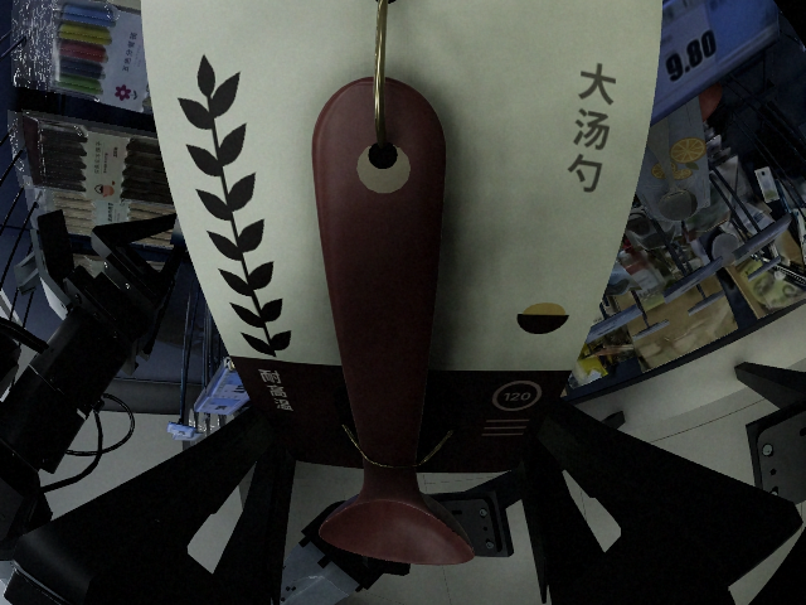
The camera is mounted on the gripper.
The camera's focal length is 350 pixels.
How far is the hanging chopstick pack at pixel 126,151 in front of your fingers, counting only the direction they point in inches?
10.8 inches
The gripper must shift which way to line up with the hanging chopstick pack at pixel 126,151, left or right?
left
